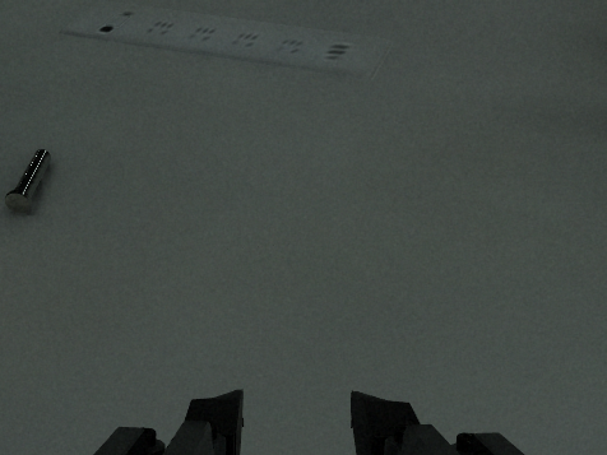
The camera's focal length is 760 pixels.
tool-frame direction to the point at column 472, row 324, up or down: down
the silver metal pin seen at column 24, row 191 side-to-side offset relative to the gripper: left: 16.8 centimeters
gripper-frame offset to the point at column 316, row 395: right: 1.6 centimeters, down: 4.3 centimeters, forward: 15.1 centimeters
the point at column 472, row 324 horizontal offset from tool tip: right: 10.3 centimeters
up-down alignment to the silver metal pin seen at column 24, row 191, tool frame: up: 5.6 centimeters
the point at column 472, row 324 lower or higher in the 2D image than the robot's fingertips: higher
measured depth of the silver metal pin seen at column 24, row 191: 50.2 centimeters
